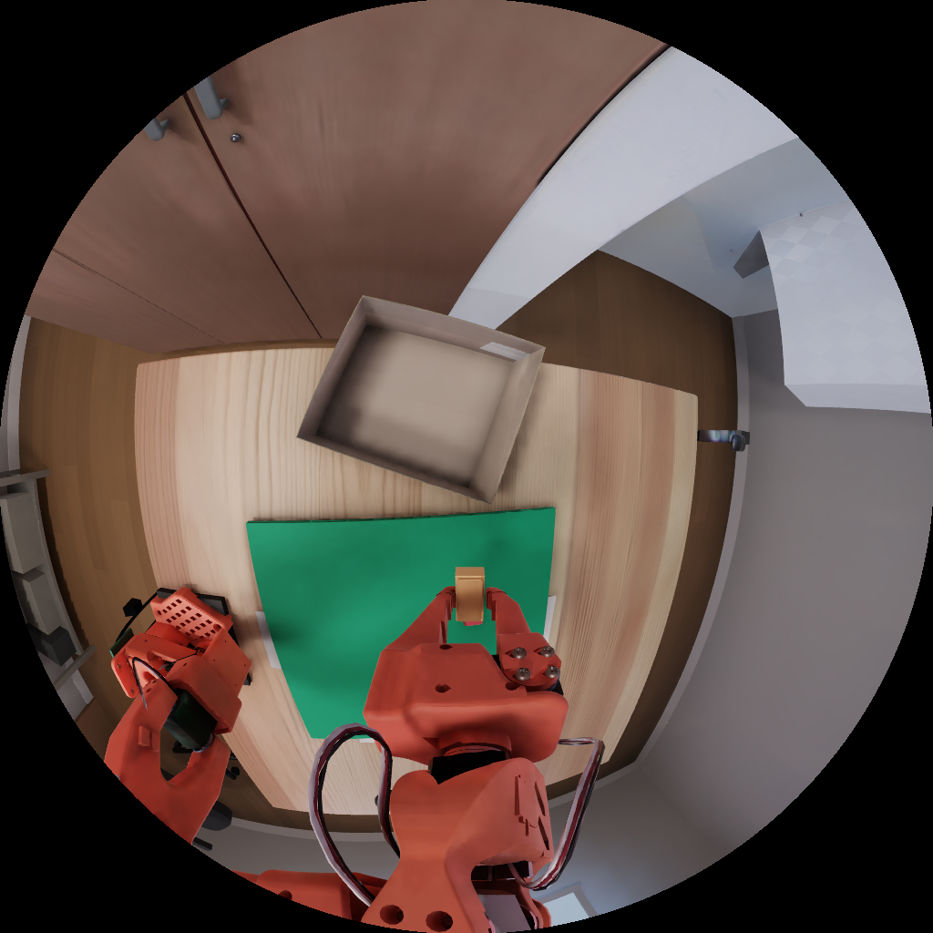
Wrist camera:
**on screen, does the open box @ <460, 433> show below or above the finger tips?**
above

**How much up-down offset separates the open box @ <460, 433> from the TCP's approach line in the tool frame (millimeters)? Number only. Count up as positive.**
80

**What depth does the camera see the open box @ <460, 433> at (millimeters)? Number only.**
246

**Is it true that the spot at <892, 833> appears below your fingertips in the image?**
yes

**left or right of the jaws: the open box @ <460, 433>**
left

